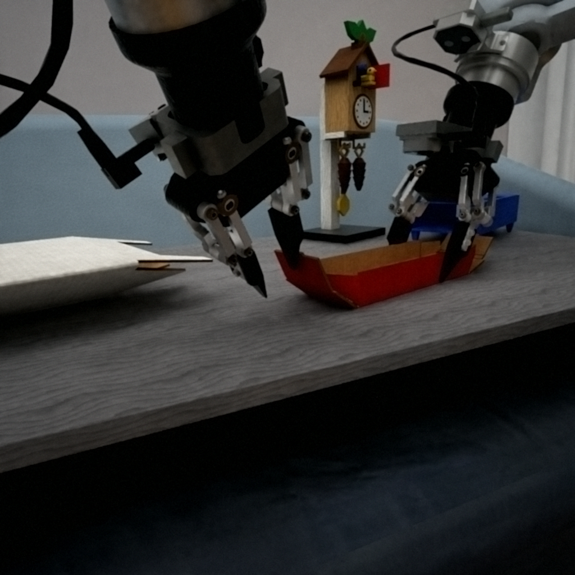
Q1. What's the depth to the crest seen at (360, 28), in centimetres?
A1. 61.0

Q2. how far away is the weight seen at (342, 175) from the tray seen at (390, 264)
Give it in centimetres.
A2. 33.1

Q3. Checking: how far is the clock stand seen at (325, 231) from my camera right now, in centimetres?
A3. 69.4

Q4. Q: distance between pixel (156, 132) and the crest seen at (360, 28), in centimetres?
A4. 49.5

Q5. Please report the distance between the lens and the tray seen at (390, 264). Give it in centimetres.
A5. 36.3

